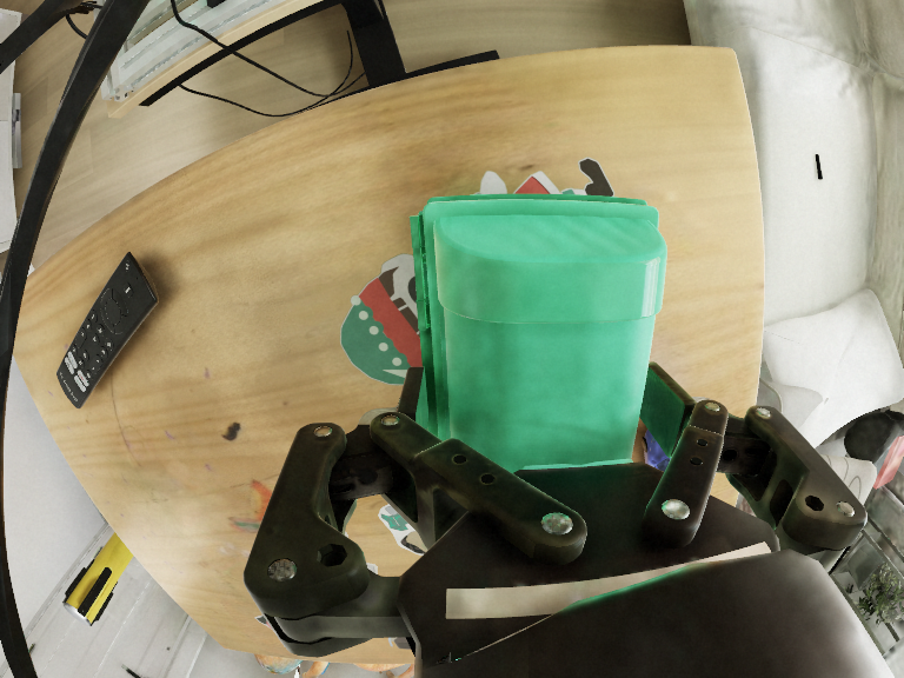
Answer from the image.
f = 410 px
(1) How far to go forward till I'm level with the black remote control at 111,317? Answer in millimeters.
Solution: 29 mm
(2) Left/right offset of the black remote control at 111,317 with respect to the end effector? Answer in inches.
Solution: 9.8 in to the left
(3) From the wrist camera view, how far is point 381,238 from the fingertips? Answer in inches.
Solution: 3.8 in
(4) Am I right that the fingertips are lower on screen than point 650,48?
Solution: Yep
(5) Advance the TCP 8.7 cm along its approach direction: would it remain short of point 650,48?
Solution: Nope
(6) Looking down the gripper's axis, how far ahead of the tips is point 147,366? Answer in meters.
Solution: 0.046 m
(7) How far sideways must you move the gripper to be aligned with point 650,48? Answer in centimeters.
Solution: 6.6 cm to the right
